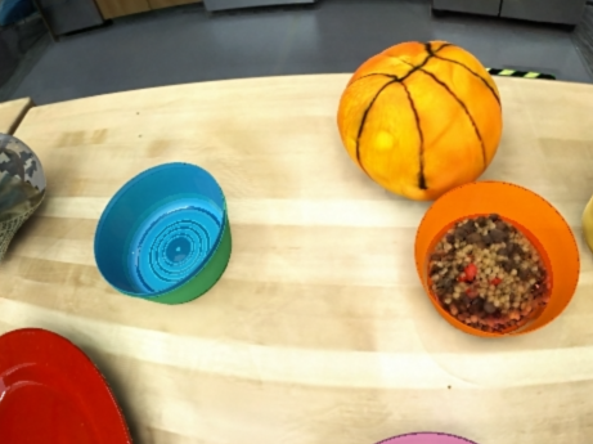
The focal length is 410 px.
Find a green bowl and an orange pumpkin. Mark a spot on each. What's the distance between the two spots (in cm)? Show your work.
Green bowl: pixel (180, 294), depth: about 27.7 cm
Orange pumpkin: pixel (408, 137), depth: about 27.9 cm
Gap in the image plane: about 20.1 cm
Depth gap = 27.9 - 27.7 = 0.2 cm
Total distance = sqrt(gap in the image plane^2 + depth gap^2) = sqrt(20.1^2 + 0.2^2) = 20.1 cm
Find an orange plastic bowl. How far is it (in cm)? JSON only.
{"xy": [537, 227], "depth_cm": 29.8}
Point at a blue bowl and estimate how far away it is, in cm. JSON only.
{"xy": [158, 218], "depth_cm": 34.4}
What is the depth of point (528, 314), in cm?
26.7
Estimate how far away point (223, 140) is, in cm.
40.5
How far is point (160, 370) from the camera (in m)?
0.28
